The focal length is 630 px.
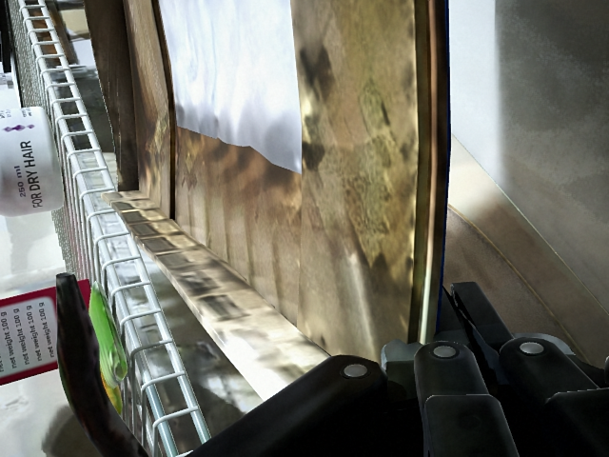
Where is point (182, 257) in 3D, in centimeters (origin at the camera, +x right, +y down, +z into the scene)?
(-5.0, 1.2, 25.9)

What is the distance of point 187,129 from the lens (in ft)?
0.968

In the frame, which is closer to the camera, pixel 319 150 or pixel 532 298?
pixel 319 150

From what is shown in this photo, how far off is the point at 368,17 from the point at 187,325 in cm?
70.3

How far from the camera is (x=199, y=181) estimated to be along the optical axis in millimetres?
284

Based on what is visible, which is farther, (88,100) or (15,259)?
(88,100)

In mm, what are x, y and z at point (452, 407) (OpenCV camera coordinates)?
(23, 28, 99)

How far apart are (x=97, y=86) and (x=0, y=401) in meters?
0.632

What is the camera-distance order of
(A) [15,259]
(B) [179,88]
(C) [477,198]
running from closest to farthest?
(B) [179,88] < (C) [477,198] < (A) [15,259]

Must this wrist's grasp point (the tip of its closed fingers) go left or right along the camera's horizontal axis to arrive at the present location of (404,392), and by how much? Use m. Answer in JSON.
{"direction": "left", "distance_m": 0.018}

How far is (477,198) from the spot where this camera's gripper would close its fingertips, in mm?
362

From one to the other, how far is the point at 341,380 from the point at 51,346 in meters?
0.449

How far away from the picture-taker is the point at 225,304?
8.26 inches

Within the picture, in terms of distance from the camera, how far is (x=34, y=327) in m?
0.506

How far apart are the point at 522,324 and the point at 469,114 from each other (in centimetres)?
18.6

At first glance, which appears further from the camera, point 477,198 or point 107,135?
point 107,135

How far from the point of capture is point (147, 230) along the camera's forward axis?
30.1 cm

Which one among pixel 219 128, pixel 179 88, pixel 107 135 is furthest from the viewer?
pixel 107 135

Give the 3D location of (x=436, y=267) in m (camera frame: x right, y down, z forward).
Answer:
(0.028, 0.008, 0.136)

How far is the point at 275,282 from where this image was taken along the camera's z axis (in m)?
0.210

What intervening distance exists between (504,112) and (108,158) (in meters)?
0.689

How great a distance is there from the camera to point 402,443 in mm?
120

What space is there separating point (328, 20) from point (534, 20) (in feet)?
1.163

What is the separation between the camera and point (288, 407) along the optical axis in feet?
0.358

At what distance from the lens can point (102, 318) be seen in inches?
16.35

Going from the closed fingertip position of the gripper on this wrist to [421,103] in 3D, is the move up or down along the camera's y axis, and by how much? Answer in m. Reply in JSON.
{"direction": "up", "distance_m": 0.049}

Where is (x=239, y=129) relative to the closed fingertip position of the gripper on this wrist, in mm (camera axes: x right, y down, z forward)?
(-61, -60, 59)
